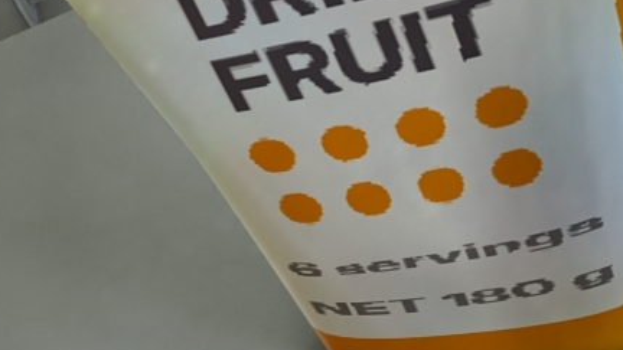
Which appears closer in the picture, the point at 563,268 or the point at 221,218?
the point at 563,268

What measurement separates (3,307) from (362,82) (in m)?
0.256

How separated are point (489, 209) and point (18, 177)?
1.071ft

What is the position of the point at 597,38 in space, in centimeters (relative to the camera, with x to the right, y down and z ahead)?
(7.3, -3.5, 32.7)

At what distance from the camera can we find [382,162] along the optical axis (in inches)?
13.94

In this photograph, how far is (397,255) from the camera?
0.375 metres

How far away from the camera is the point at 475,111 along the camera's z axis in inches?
13.35

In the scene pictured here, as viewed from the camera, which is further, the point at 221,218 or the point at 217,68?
the point at 221,218

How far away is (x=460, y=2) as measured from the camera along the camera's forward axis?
32.1 centimetres

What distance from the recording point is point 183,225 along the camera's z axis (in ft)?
1.759

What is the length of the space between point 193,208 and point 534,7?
0.828 feet

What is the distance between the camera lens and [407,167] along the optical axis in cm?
35.4

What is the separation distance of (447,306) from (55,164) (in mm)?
289

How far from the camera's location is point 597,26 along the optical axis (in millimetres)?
325

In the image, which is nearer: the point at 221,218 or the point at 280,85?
the point at 280,85

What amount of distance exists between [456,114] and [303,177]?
50 mm

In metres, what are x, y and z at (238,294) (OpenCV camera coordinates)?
(-0.027, 0.045, 0.484)

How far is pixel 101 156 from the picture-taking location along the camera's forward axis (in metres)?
0.610

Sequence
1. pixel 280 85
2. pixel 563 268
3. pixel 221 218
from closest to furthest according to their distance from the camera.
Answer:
pixel 280 85 → pixel 563 268 → pixel 221 218

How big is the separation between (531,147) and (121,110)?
332mm

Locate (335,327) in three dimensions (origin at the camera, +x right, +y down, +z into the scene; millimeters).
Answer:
(8, 48, 409)

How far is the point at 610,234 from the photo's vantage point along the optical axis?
36.2 centimetres

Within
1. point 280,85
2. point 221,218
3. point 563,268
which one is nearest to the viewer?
point 280,85
